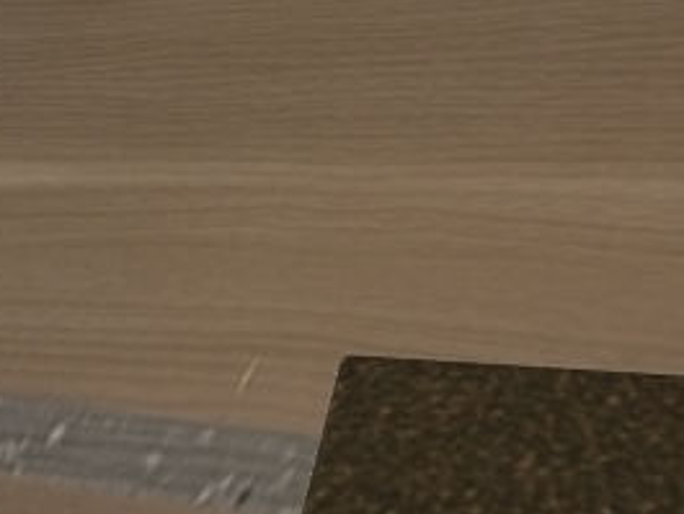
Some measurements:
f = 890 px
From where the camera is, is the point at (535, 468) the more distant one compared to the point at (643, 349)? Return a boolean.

false

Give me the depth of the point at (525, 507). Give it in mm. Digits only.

111

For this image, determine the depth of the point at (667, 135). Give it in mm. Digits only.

239

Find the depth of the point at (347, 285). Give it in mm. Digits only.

262

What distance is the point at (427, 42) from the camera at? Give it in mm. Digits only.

304

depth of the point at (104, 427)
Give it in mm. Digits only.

273

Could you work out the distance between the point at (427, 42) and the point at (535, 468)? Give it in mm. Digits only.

212

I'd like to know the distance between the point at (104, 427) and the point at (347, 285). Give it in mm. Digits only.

82

